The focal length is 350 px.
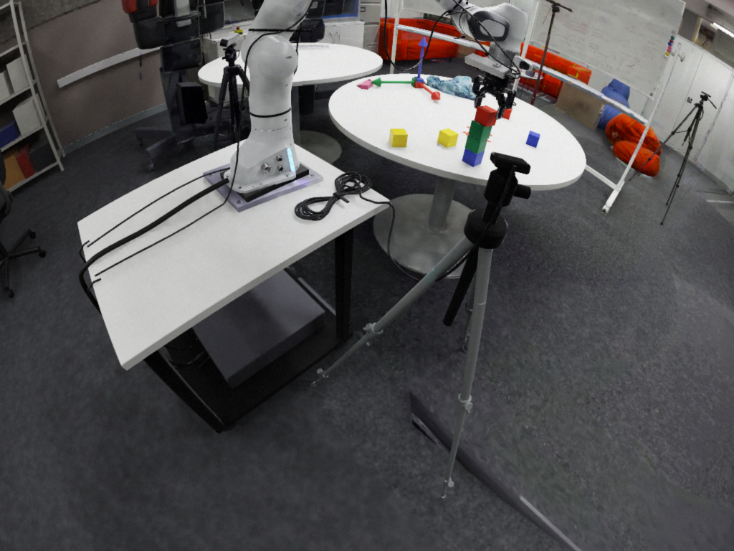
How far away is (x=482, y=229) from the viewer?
55.5cm

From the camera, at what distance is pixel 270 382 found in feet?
3.855

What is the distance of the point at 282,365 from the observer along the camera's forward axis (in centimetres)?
122.5

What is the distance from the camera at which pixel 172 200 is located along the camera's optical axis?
876mm

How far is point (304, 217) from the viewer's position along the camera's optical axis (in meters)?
0.827

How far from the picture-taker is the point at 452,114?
4.484ft

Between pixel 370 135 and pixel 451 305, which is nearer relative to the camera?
pixel 451 305

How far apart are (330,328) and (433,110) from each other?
1.022 metres

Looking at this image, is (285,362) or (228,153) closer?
(228,153)

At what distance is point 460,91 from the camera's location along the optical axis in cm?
153.2

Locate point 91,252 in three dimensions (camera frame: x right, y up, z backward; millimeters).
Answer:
(-741, 61, -724)

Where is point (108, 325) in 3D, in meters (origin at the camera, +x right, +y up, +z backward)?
(-0.552, -0.106, -0.592)

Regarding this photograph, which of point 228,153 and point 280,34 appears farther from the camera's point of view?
point 228,153

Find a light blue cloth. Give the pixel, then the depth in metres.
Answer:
(464,86), 1.549 metres

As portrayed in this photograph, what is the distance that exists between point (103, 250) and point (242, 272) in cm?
41.0

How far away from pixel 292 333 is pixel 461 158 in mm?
852

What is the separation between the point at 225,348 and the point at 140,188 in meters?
0.625

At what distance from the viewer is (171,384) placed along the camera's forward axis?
0.737 m
